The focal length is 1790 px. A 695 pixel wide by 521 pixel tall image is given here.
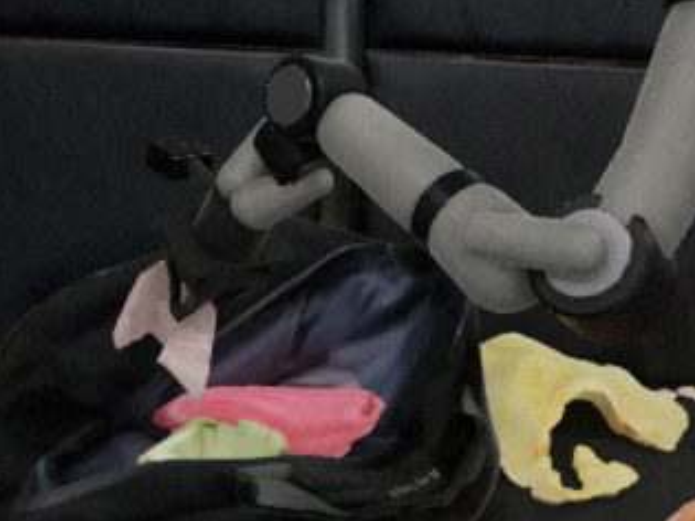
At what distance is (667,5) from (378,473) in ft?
1.669

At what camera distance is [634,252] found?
1.163 m

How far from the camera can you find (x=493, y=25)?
1.861 meters

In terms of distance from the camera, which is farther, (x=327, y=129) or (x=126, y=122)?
(x=126, y=122)

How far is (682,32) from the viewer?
1193 millimetres

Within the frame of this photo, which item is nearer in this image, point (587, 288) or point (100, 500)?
point (587, 288)

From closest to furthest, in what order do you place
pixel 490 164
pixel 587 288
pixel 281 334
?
pixel 587 288
pixel 281 334
pixel 490 164

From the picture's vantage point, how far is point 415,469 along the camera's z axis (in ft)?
5.093

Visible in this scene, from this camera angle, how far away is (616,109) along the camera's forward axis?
191.8 centimetres

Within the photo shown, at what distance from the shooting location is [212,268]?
4.684 feet

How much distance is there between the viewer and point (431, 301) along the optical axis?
1.709 m

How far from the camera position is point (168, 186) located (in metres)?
1.796

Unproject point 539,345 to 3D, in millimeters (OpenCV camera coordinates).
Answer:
(199, 88, 1848)

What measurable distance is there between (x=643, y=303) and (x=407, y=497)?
40.4cm

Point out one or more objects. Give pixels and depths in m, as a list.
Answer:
- pale pink towel (153, 296): 1.513 m
- cloth (334, 378): 1.731 m
- pale yellow towel (515, 365): 1.780 m

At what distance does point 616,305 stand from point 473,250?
0.357 ft

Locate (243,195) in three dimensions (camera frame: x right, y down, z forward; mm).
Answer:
(-81, -51, 1400)

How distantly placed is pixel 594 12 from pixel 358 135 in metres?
0.665
